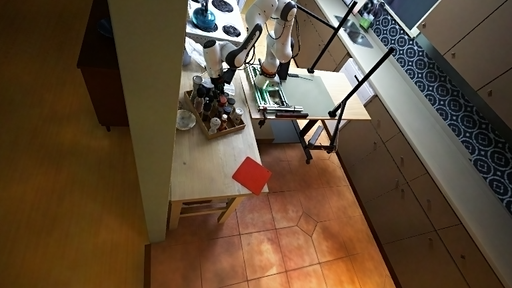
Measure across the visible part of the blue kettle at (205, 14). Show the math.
Actual size ~ 18.0 cm
Edges: (192, 14), (214, 14)
Size in pixels = 214 - 192 = 22 px
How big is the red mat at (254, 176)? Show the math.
Actual size ~ 18.5 cm
Edges: (239, 166), (265, 184)
Size in pixels = sqrt((265 - 239)**2 + (184 - 166)**2) = 32 px
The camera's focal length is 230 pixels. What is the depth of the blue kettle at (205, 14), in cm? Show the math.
Distance from the camera = focal length * actual size / size in pixels = 230 * 18.0 / 22 = 188.2 cm
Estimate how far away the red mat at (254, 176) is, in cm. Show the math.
Distance from the camera = focal length * actual size / size in pixels = 230 * 18.5 / 32 = 133.0 cm
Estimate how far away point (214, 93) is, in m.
1.298
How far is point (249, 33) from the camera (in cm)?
114.3
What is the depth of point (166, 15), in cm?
35.8
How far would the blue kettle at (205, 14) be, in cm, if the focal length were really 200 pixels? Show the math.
Distance from the camera = focal length * actual size / size in pixels = 200 * 18.0 / 22 = 163.6 cm
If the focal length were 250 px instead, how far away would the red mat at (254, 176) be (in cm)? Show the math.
Distance from the camera = focal length * actual size / size in pixels = 250 * 18.5 / 32 = 144.5 cm
